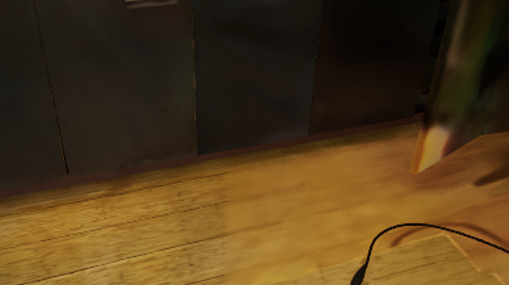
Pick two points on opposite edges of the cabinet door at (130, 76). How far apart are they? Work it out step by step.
Actual size ≈ 40.0 cm
Edges: (50, 82), (194, 72)
Size in pixels = √((194 - 50)² + (82 - 72)²) = 144 px
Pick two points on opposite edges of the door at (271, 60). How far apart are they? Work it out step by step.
Actual size ≈ 39.7 cm
Edges: (193, 63), (315, 59)
Size in pixels = √((315 - 193)² + (63 - 59)²) = 122 px
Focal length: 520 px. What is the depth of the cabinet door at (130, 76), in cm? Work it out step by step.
Distance from the camera = focal length · actual size / size in pixels = 520 · 40.0 / 144 = 144.4 cm
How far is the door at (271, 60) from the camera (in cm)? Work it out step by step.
Distance from the camera = focal length · actual size / size in pixels = 520 · 39.7 / 122 = 169.2 cm
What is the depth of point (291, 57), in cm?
165.1
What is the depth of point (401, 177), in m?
1.835
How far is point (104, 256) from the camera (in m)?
1.489
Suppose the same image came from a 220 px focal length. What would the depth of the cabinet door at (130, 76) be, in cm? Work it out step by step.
Distance from the camera = focal length · actual size / size in pixels = 220 · 40.0 / 144 = 61.1 cm
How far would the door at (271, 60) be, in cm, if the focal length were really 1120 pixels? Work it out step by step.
Distance from the camera = focal length · actual size / size in pixels = 1120 · 39.7 / 122 = 364.5 cm
